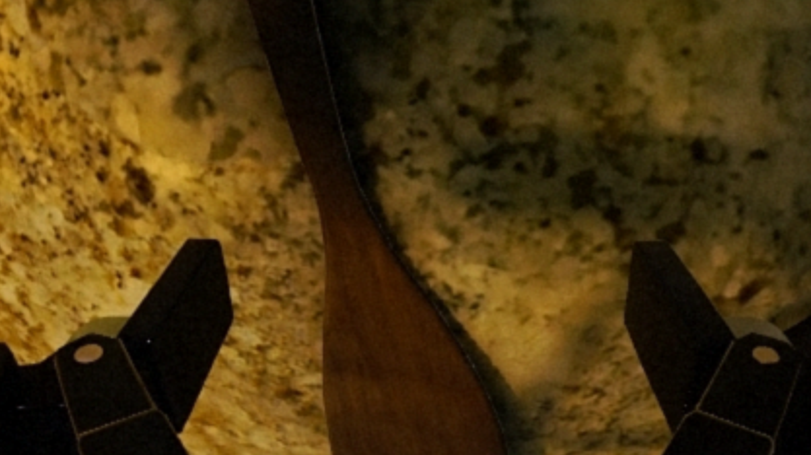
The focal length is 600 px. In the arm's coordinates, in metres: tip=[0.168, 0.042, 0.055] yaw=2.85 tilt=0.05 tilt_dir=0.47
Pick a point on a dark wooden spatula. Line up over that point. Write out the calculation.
Dark wooden spatula: pixel (403, 384)
Going straight down, the gripper lands at: (438, 154)
Error right in the picture ≈ -0.013 m
Error up in the picture ≈ -0.090 m
Picture right, in the arm's axes = (cos(yaw), sin(yaw)) = (cos(2.85), sin(2.85)) = (-0.958, 0.287)
Picture up, in the arm's axes = (-sin(yaw), cos(yaw)) = (-0.287, -0.958)
Move = error right × picture right + error up × picture up = -0.013 × (-0.958, 0.287) + (-0.090) × (-0.287, -0.958) = (0.038, 0.082) m
Goal = tip + move = (0.168, 0.042) + (0.038, 0.082) = (0.206, 0.124) m
Distance to move = √(0.038² + 0.082²) = 0.090 m
Lined up already (within 0.02 m)? 0.090 ≥ 0.02, so no
